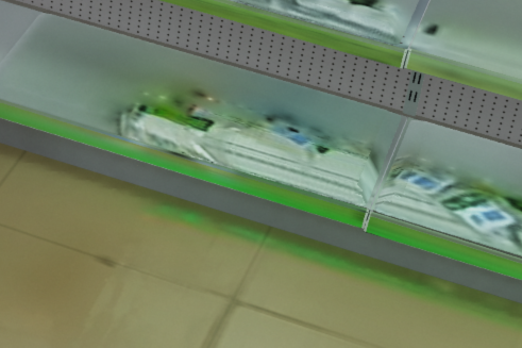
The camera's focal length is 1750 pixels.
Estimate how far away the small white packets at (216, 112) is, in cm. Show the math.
True span ≈ 88.9 cm
Opposite edges: (8, 52), (383, 161)
Apparent span = √((383 - 8)² + (161 - 52)²) = 391 px
Depth = focal length · true span / apparent span = 1750 · 88.9 / 391 = 397.9 cm
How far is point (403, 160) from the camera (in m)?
3.842
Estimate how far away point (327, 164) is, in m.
3.788
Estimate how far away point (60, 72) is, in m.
3.983
